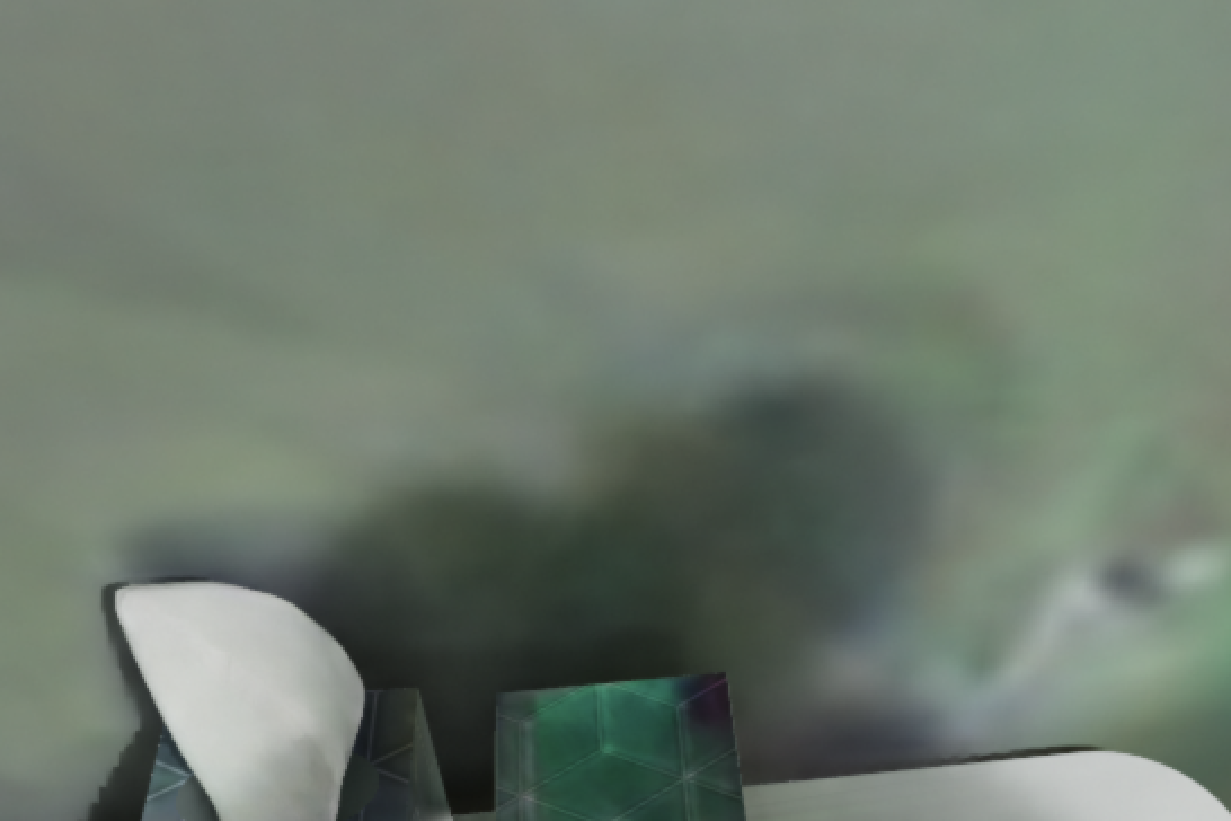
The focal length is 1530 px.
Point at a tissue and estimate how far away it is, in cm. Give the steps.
Location: (273, 713)
Opposite edges: (178, 745), (349, 659)
Apparent size = sqrt((349 - 178)^2 + (745 - 659)^2) = 191 px
Actual size ≈ 7.8 cm
Depth = focal length * actual size / apparent size = 1530 * 7.8 / 191 = 62.5 cm
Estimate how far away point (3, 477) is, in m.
0.63
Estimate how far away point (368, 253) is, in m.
0.58
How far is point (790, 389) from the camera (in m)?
0.67
